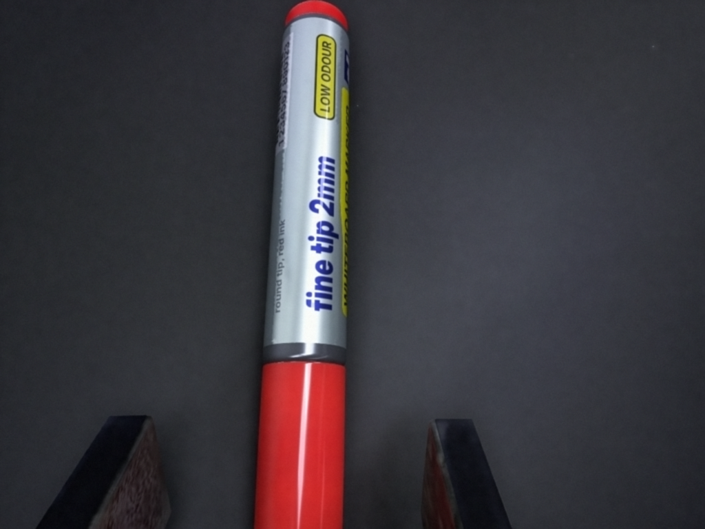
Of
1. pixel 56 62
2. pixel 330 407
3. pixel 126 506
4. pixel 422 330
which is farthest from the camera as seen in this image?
pixel 56 62

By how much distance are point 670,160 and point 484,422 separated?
8.7 centimetres

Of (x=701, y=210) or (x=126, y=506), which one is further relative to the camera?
(x=701, y=210)

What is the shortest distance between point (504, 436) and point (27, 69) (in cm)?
16.1

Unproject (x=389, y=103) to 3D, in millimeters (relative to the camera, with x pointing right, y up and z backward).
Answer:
(10, 45, -140)

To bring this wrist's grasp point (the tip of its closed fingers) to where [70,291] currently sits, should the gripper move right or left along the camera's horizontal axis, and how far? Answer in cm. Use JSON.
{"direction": "left", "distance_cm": 6.0}

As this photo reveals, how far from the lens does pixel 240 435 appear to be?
0.112 m

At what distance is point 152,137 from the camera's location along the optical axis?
0.137 metres

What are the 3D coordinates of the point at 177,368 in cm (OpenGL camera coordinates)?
(-4.1, -2.4, -11.7)

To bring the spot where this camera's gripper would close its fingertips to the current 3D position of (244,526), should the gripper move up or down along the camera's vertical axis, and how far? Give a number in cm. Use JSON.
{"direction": "down", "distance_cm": 2.3}

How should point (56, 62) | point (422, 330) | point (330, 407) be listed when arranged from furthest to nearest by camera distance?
point (56, 62) → point (422, 330) → point (330, 407)

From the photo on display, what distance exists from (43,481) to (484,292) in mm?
108

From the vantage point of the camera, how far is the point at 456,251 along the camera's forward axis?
0.126 m

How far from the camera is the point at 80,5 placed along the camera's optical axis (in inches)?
5.95

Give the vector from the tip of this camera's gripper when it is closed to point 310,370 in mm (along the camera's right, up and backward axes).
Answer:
(1, 11, -12)

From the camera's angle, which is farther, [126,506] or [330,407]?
[330,407]

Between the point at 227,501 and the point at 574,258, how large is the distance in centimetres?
9.9

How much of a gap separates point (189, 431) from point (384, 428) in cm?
4.4

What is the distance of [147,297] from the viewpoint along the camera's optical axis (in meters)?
0.122

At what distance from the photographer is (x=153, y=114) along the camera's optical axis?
0.139 m

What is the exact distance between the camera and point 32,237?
0.127 m

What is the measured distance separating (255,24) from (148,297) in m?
0.086

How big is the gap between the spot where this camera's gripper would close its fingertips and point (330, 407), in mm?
14

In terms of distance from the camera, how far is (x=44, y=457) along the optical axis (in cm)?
11.1

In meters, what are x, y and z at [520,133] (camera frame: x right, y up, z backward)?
(0.046, 0.036, -0.137)

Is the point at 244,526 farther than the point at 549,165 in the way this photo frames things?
No

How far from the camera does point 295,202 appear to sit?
0.111m
